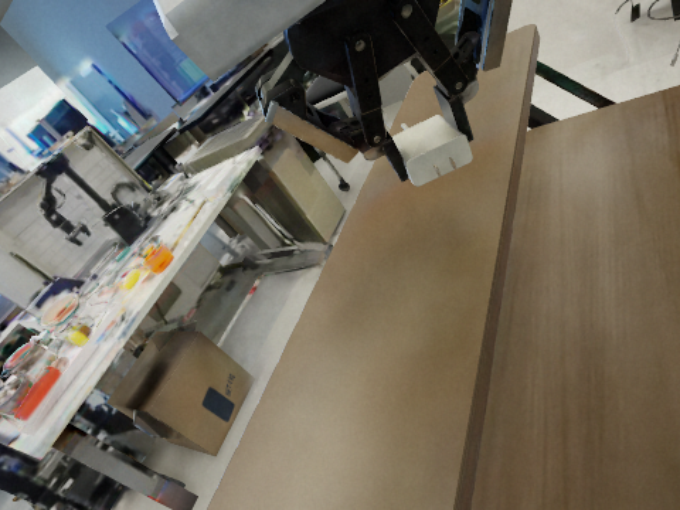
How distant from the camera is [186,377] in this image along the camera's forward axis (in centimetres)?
140.4

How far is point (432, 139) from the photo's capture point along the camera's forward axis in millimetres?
264

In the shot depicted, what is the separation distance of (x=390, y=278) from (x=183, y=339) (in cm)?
135.6

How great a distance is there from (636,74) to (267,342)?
1803mm

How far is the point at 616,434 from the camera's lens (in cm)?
28.4

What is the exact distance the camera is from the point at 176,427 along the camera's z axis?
1.35 m

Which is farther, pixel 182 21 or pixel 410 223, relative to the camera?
pixel 410 223

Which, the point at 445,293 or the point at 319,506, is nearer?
the point at 319,506

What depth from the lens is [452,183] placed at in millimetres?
346

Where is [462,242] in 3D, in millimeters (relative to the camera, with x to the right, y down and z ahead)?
(82, -8, 290)

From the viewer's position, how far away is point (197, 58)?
10.5cm

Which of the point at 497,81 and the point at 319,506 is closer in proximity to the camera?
the point at 319,506

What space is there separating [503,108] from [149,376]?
1.43 metres

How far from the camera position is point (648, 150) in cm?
43.9

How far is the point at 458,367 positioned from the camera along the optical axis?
225 mm

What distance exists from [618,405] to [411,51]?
264 mm

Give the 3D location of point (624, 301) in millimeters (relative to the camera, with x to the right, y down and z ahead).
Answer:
(220, 36, 343)
